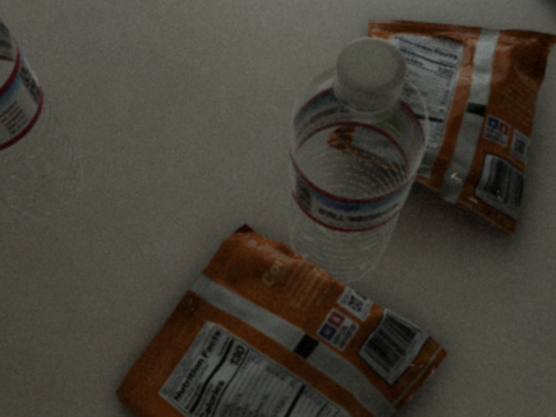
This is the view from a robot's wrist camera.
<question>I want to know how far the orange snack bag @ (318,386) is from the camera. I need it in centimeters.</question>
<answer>36.2cm</answer>
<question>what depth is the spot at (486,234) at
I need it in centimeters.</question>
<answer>43.9cm</answer>
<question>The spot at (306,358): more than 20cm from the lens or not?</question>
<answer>Yep</answer>
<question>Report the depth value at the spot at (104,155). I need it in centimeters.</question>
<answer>46.5cm</answer>
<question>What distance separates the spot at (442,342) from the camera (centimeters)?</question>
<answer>40.8cm</answer>
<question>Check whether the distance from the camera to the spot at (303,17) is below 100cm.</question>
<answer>Yep</answer>
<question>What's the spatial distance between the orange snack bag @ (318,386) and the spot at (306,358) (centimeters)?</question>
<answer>1.7cm</answer>
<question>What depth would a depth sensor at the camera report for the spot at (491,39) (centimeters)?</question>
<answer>46.4cm</answer>
